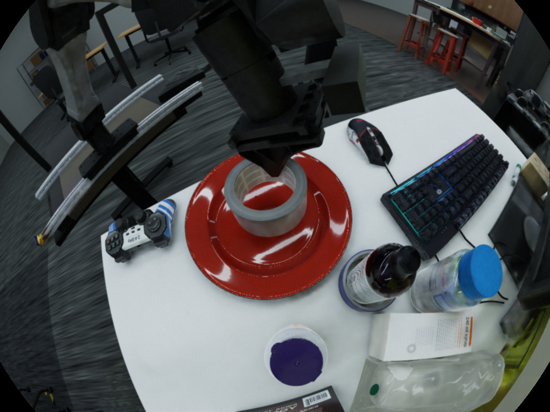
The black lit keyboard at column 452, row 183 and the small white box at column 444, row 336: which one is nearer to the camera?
small white box
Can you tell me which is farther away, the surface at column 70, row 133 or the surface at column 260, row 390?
surface at column 70, row 133
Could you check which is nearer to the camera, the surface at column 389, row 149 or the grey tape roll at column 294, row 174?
grey tape roll at column 294, row 174
